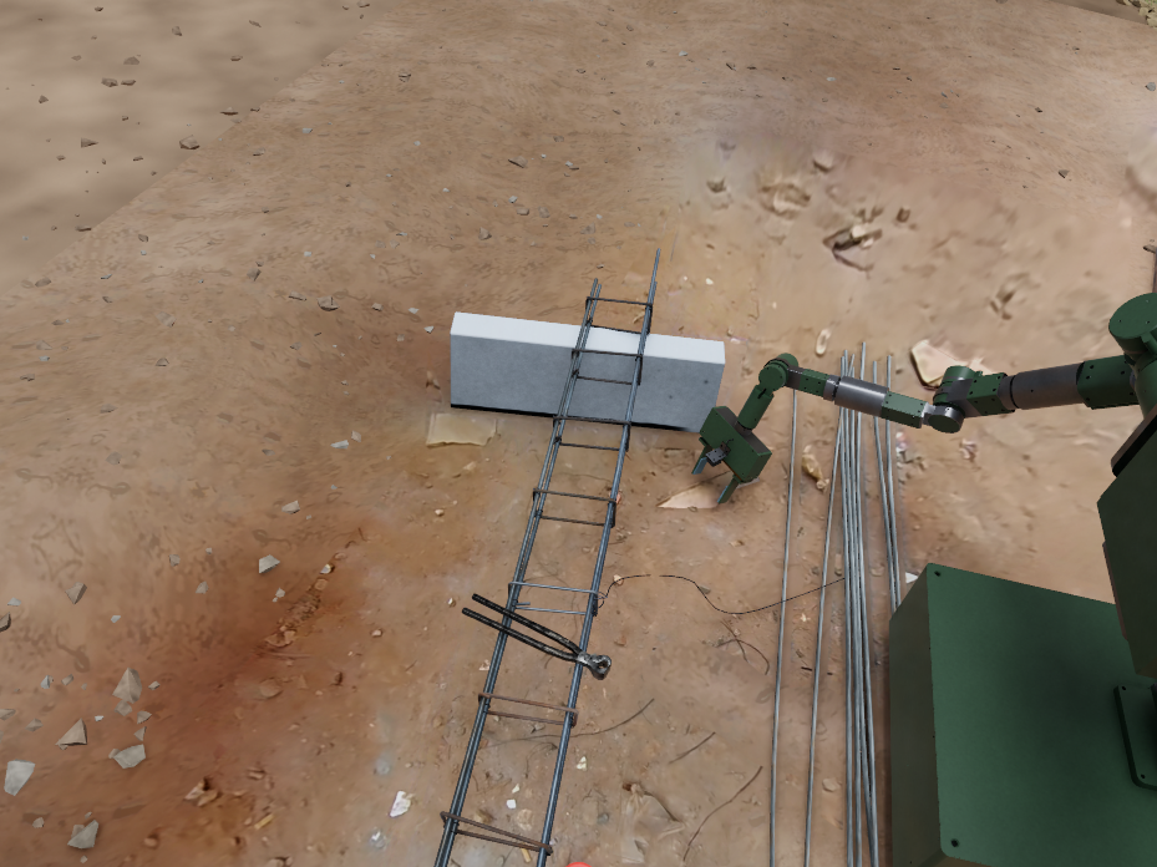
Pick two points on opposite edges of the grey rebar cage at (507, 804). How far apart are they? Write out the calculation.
Physical span ≈ 13.7 cm
Endpoints: (454, 793), (554, 815)
Span in the image = √((554 - 454)² + (815 - 793)²) = 102 px
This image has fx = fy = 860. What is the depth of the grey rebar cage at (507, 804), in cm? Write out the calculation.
Distance = focal length × physical span / span in the image = 860 × 13.7 / 102 = 115.5 cm
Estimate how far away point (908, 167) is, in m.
2.972
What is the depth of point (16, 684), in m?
1.437
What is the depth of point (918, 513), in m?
1.944
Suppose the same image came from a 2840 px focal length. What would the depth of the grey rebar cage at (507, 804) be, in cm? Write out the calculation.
Distance = focal length × physical span / span in the image = 2840 × 13.7 / 102 = 381.5 cm
